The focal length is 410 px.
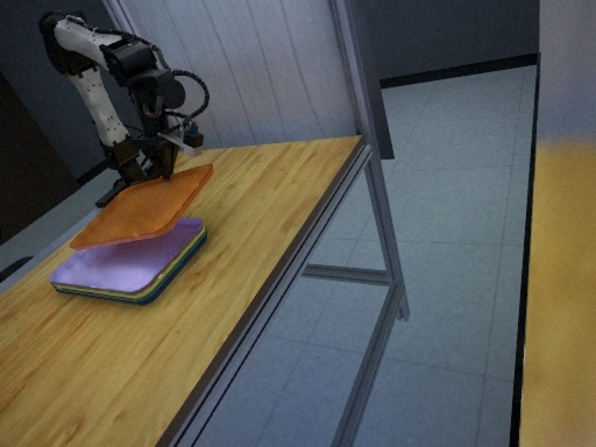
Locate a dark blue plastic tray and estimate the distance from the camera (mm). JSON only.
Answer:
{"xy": [146, 302], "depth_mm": 735}

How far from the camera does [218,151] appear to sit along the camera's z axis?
1.285 metres

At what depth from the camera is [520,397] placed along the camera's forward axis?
1.062 m

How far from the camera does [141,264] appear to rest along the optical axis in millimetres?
809

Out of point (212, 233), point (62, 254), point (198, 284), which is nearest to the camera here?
point (198, 284)

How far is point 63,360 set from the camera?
0.691m

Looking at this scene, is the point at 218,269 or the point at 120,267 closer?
the point at 218,269

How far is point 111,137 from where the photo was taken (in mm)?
1086

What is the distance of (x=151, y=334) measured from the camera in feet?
2.211

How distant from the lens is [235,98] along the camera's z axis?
4.097ft

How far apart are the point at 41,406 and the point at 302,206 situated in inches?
21.75

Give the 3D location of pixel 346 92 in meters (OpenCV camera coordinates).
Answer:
(0.126, -0.341, 1.079)

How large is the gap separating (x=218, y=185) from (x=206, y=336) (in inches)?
20.70

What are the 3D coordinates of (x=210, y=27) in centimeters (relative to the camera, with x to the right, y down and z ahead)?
(-24.2, -54.0, 114.0)

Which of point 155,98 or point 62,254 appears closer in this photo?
point 155,98

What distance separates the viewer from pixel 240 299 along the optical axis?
67.6 cm

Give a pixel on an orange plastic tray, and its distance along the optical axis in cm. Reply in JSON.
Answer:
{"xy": [143, 199], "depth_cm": 91.5}

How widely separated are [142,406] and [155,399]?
0.060 feet

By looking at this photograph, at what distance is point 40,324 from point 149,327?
0.277 metres
